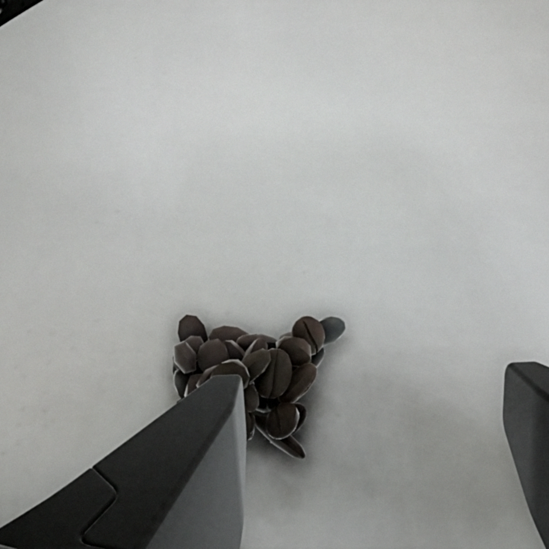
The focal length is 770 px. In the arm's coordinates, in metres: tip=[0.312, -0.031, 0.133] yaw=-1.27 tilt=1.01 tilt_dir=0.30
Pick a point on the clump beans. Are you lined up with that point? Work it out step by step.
Clump beans: pixel (271, 361)
Spot straight below the gripper: (359, 536)
Offset right in the picture ≈ -0.016 m
Offset up in the picture ≈ 0.026 m
Picture right, in the arm's axes = (cos(yaw), sin(yaw)) = (cos(-1.27), sin(-1.27)) = (0.296, -0.955)
Picture up, in the arm's axes = (-sin(yaw), cos(yaw)) = (0.955, 0.296)
Move = offset right * picture right + offset up * picture up = -0.016 * (0.296, -0.955) + 0.026 * (0.955, 0.296) = (0.020, 0.023) m
Target = tip + move = (0.312, -0.031) + (0.020, 0.023) = (0.332, -0.008) m
Distance to move = sqrt(0.020^2 + 0.023^2) = 0.030 m
Lined up (within 0.02 m)? 0.030 >= 0.02, so no
